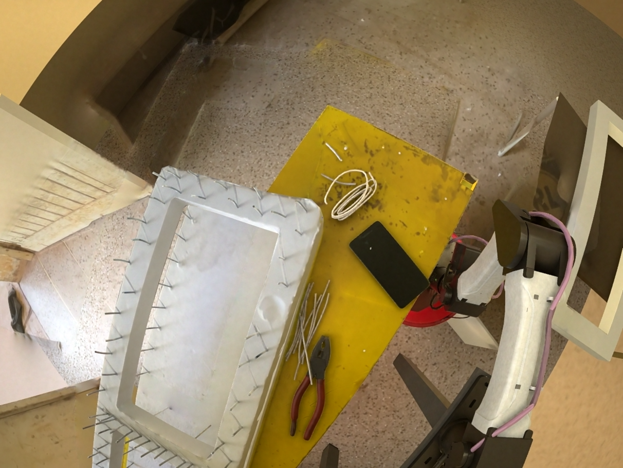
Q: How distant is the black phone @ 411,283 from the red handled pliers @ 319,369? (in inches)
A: ~8.4 inches
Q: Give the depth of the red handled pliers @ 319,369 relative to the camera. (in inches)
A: ~19.9 inches
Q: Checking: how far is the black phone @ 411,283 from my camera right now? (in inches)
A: ~20.4 inches
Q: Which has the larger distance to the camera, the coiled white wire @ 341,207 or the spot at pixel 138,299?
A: the coiled white wire @ 341,207
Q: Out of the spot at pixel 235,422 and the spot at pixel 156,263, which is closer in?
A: the spot at pixel 235,422
